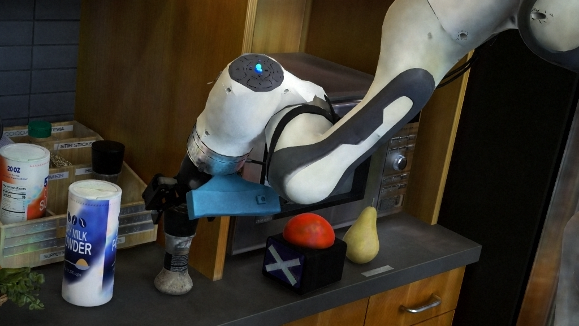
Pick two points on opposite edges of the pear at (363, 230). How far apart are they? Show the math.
Real span: about 5.6 cm
Edges: (346, 232), (376, 230)
Span in pixels = sqrt((376 - 346)^2 + (232 - 230)^2) = 30 px
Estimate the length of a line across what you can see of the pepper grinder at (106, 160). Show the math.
Real span: about 5.6 cm
Edges: (91, 158), (122, 163)
Span in pixels = sqrt((122 - 91)^2 + (163 - 158)^2) = 31 px
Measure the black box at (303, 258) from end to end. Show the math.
Real span: about 13.0 cm
Edges: (276, 282), (334, 232)
Span in pixels = sqrt((334 - 276)^2 + (282 - 232)^2) = 77 px
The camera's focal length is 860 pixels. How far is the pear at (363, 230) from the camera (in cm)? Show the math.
Distance from the camera = focal length * real span / span in pixels = 860 * 5.6 / 30 = 160.5 cm
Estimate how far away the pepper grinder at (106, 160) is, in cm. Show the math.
Distance from the camera = focal length * real span / span in pixels = 860 * 5.6 / 31 = 155.4 cm
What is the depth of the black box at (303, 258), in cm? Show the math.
Distance from the camera = focal length * real span / span in pixels = 860 * 13.0 / 77 = 145.2 cm
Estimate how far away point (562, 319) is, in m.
1.10
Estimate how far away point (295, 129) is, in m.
1.13
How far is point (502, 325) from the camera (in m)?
1.76
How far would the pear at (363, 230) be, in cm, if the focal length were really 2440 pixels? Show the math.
Distance from the camera = focal length * real span / span in pixels = 2440 * 5.6 / 30 = 455.5 cm
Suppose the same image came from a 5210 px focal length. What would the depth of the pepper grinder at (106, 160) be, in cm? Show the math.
Distance from the camera = focal length * real span / span in pixels = 5210 * 5.6 / 31 = 941.2 cm
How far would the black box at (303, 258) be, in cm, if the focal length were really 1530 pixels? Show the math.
Distance from the camera = focal length * real span / span in pixels = 1530 * 13.0 / 77 = 258.3 cm
